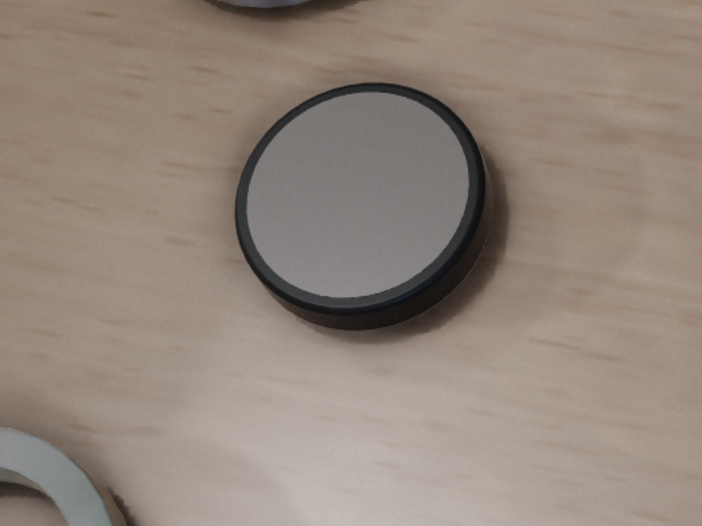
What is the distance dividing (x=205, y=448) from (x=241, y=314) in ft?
0.092

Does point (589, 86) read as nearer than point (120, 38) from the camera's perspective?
Yes

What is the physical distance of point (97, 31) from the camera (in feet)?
1.339

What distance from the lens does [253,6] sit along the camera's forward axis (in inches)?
15.61

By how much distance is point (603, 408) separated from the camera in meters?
0.344

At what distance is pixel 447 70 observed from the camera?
15.04 inches

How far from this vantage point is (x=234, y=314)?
371 mm

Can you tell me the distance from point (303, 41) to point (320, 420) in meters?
0.084

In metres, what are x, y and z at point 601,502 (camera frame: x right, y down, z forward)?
(0.045, 0.043, 0.337)

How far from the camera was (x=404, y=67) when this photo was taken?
1.263 ft

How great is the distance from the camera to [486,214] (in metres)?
0.358

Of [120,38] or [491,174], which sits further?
[120,38]

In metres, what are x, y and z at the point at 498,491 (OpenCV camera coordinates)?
(0.027, 0.042, 0.342)

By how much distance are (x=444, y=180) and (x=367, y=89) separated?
2.7 cm

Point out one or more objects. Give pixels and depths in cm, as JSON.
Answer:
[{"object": "black-rimmed grey lid", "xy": [346, 187], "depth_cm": 36.3}]

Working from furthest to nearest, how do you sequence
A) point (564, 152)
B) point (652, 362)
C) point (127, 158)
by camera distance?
point (127, 158) > point (564, 152) > point (652, 362)

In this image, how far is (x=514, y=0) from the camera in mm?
385

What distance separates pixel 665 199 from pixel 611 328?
2.8 centimetres
